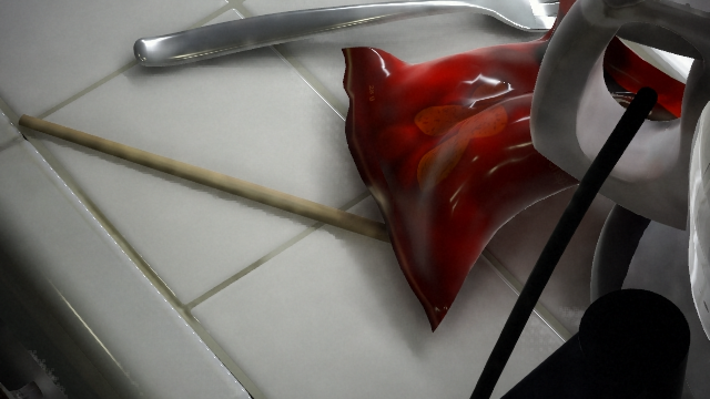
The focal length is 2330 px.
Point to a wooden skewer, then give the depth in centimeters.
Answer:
(36, 123), 92.3 centimeters

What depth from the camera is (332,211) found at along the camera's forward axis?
0.89 metres

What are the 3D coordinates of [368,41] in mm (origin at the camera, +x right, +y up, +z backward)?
(6, 64, -947)

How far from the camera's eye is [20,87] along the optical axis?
939 mm

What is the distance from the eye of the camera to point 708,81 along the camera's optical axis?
0.73 metres

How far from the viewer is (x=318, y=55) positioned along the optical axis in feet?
3.10

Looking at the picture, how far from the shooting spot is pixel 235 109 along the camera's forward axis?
928mm

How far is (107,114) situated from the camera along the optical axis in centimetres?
92.9

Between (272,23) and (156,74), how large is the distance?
5.1 cm

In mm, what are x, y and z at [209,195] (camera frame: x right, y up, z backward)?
(-57, 2, -903)

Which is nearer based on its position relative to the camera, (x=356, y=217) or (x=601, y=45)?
(x=601, y=45)

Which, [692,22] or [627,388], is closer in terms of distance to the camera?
[627,388]

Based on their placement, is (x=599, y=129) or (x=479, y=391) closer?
(x=479, y=391)

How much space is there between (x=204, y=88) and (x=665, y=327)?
457mm

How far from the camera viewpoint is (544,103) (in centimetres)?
77.2

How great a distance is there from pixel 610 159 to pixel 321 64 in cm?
50.0

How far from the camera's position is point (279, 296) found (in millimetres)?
874

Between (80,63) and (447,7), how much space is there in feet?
0.49

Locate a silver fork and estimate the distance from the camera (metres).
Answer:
(245, 36), 0.940 metres
